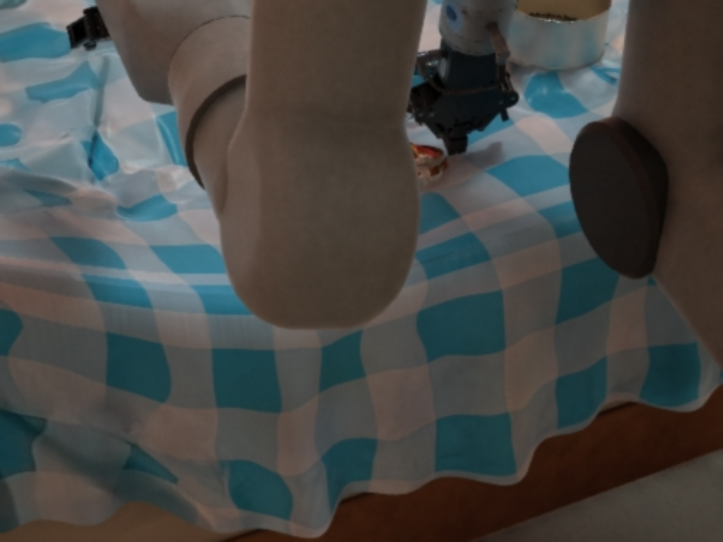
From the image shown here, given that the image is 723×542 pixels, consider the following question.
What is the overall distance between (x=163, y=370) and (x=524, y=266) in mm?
305

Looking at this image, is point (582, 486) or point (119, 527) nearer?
point (119, 527)

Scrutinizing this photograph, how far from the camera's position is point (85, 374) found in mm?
1406

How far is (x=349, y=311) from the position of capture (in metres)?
1.012

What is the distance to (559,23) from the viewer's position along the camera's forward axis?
5.643 ft

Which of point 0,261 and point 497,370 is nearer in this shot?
point 0,261

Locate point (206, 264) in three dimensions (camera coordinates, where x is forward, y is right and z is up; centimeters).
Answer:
(151.3, -11.9, 0.5)

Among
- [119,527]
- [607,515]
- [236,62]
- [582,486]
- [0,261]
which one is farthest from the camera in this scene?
[582,486]

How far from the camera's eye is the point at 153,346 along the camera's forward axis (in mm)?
1425

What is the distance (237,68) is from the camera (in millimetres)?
1096

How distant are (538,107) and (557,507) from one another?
35.4 cm

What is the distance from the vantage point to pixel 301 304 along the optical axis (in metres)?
1.001

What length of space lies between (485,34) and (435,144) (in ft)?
0.656

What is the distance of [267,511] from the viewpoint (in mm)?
1535

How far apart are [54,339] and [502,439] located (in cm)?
40.4

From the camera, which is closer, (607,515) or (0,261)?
(0,261)

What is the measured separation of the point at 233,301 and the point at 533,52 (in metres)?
0.435

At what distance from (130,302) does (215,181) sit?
369 millimetres

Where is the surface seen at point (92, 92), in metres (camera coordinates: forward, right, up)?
(1.720, -0.235, 0.156)

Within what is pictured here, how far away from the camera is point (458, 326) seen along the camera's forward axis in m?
1.545

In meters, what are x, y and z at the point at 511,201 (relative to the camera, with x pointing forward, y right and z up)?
(1.593, 0.122, 0.057)

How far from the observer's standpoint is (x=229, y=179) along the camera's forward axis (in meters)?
1.044

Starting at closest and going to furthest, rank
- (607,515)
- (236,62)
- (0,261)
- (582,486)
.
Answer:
1. (236,62)
2. (0,261)
3. (607,515)
4. (582,486)
